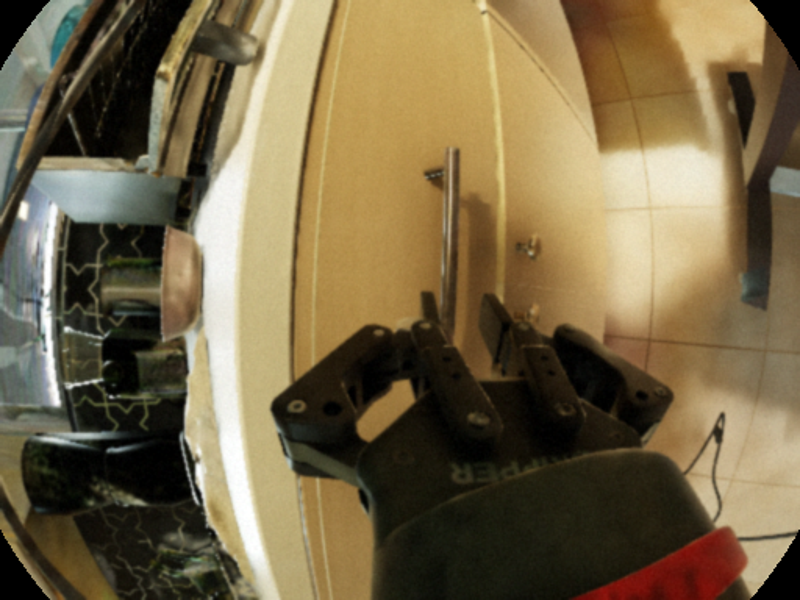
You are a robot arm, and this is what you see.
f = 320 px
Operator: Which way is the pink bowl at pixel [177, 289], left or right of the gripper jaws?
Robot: left
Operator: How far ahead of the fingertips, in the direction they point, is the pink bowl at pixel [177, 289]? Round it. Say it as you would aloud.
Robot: six centimetres
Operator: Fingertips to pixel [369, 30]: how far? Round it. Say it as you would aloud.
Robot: twenty-three centimetres
